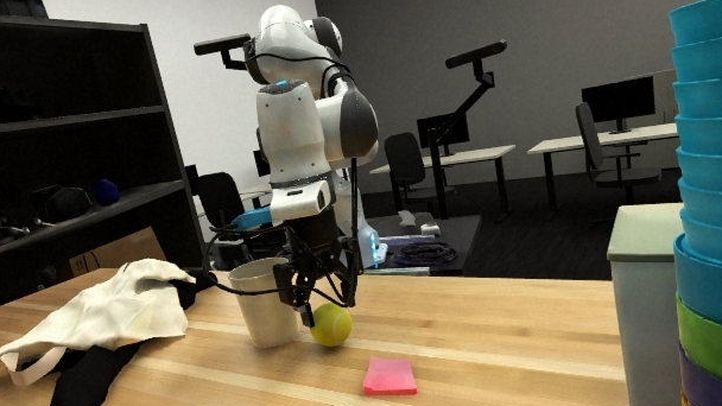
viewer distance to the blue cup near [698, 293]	0.234 m
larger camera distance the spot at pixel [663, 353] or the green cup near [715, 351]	The spot at pixel [663, 353]
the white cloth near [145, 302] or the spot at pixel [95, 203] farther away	The spot at pixel [95, 203]
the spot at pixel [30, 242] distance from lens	1.664 m
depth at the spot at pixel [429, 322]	0.745 m
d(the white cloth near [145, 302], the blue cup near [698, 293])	0.855 m
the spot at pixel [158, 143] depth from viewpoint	2.242 m
